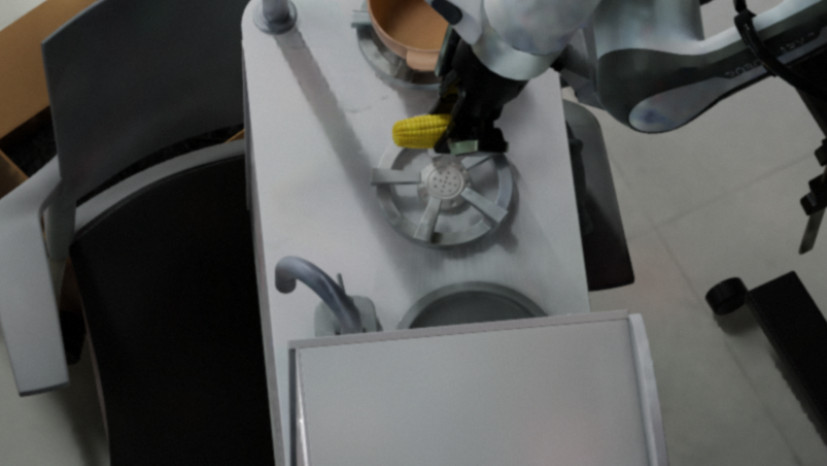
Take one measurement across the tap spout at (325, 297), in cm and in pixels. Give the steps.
True size ≈ 9.4 cm
Edge pixels: (277, 264), (361, 322)
Size in pixels = sqrt((361 - 277)^2 + (322 - 264)^2) = 102 px
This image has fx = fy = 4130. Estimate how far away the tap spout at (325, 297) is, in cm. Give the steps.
Depth = focal length * true size / size in pixels = 4130 * 9.4 / 102 = 380.6 cm
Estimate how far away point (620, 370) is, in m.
3.455
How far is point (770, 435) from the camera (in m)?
4.808
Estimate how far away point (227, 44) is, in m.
4.235
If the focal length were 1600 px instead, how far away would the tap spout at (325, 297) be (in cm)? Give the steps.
Depth = focal length * true size / size in pixels = 1600 * 9.4 / 102 = 147.5 cm
